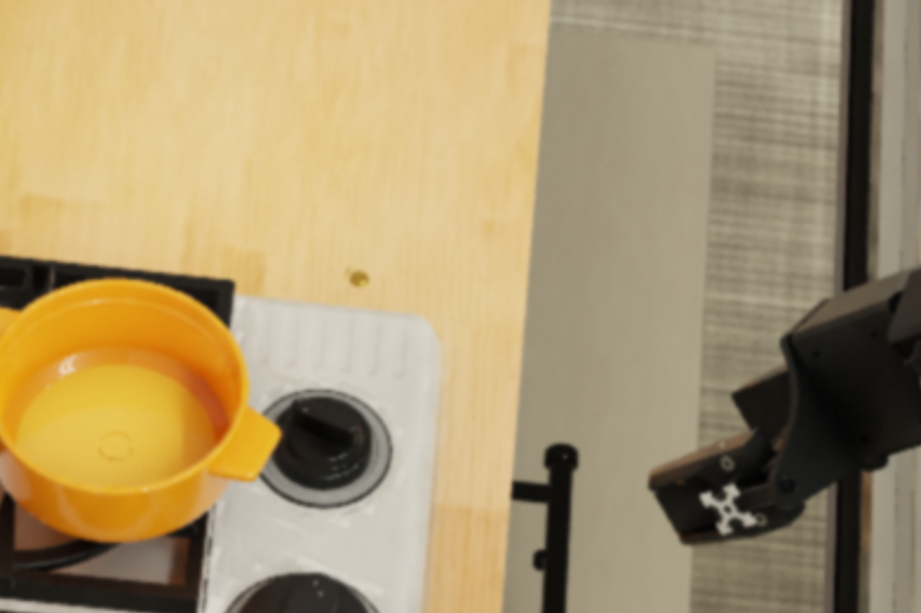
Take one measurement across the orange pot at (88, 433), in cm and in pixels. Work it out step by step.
Actual size ~ 9.6 cm
Edge pixels: (76, 284), (168, 532)
Size in the image = sqrt((168 - 76)**2 + (532 - 284)**2) = 265 px
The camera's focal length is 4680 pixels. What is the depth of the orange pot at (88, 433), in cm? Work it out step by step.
Depth = focal length * actual size / size in the image = 4680 * 9.6 / 265 = 169.5 cm
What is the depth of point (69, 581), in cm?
162.6
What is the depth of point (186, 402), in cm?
165.8
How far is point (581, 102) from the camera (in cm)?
190.5
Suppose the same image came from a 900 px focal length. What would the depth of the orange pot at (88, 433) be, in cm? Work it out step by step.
Depth = focal length * actual size / size in the image = 900 * 9.6 / 265 = 32.6 cm
